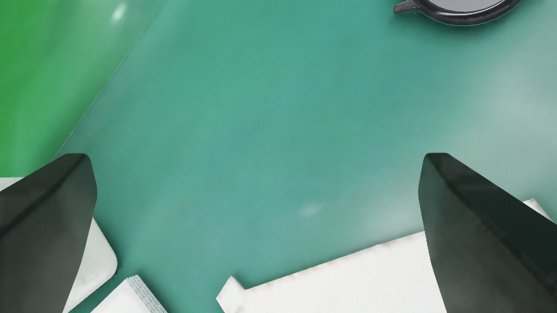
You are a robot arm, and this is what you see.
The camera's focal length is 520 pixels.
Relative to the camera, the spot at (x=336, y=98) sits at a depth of 20.2 centimetres.
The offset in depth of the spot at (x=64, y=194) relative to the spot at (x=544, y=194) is -8.9 centimetres.
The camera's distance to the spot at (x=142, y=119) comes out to 22.9 centimetres.
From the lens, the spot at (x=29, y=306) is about 8.1 centimetres away.
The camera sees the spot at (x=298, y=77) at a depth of 20.7 centimetres.
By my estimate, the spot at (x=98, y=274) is 21.5 centimetres from the camera.
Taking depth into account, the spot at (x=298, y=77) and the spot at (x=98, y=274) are 11.5 centimetres apart.
